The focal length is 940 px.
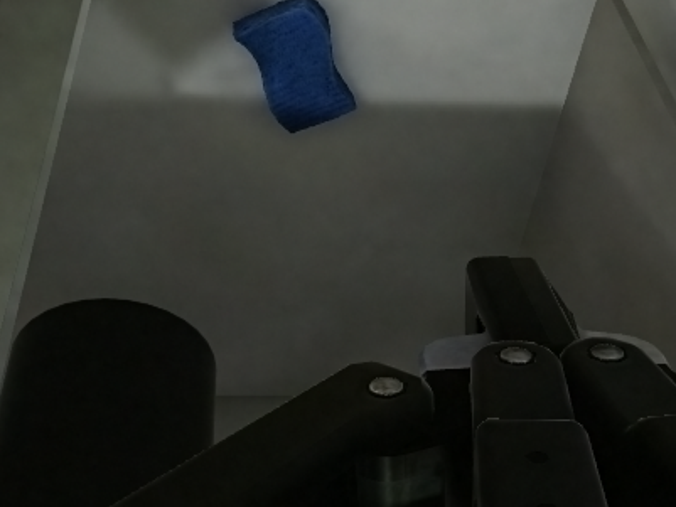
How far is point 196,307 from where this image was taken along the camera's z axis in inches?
40.87

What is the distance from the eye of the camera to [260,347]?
1096 millimetres

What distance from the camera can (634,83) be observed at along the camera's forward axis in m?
0.710

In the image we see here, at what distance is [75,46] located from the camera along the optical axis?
633 mm

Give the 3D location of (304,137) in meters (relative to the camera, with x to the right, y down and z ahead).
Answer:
(-0.032, -0.109, 0.875)

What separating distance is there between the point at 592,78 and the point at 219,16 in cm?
31.9

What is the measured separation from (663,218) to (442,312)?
43.5 centimetres

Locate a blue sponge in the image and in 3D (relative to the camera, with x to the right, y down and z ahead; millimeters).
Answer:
(295, 41), at (-35, -175, 770)

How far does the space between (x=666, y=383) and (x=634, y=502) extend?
1.9 cm

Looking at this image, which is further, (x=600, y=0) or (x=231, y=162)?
(x=231, y=162)

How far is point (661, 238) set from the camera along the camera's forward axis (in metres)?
0.661

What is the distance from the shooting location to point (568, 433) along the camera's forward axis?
0.100 meters

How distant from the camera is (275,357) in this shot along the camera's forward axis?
111.1 centimetres

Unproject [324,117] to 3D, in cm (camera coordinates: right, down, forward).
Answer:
(-1.2, -12.1, 82.6)

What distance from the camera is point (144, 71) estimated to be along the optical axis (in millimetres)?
812

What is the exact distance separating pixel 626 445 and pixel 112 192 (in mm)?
847

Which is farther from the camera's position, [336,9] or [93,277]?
[93,277]

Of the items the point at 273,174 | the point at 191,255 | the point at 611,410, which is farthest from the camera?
the point at 191,255
